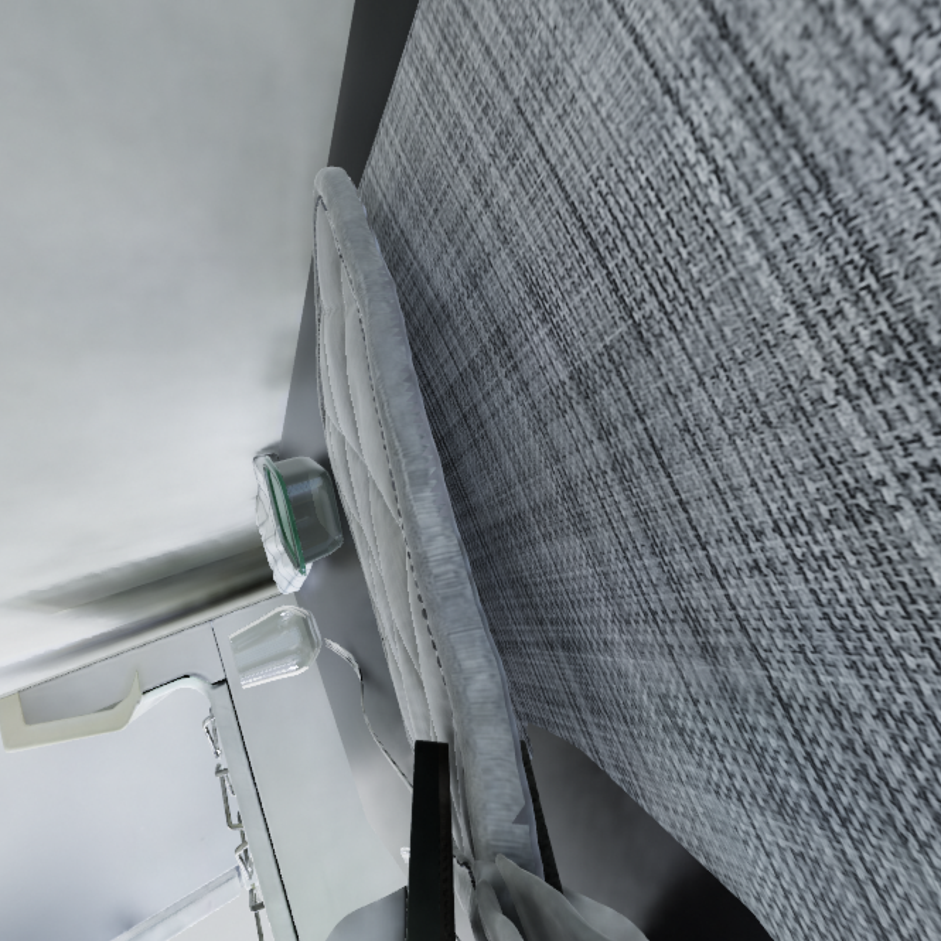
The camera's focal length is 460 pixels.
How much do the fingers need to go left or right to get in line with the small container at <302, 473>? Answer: 10.1cm to the left to line up with the small container at <302, 473>.
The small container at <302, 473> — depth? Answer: 35.0cm, roughly.
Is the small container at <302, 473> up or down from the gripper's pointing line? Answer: For pointing at the small container at <302, 473>, the required vertical shift in gripper coordinates is down.
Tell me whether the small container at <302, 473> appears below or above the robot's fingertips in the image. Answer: The small container at <302, 473> appears above the robot's fingertips in the image.
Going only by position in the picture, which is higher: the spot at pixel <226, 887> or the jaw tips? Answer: The jaw tips are higher in the picture.
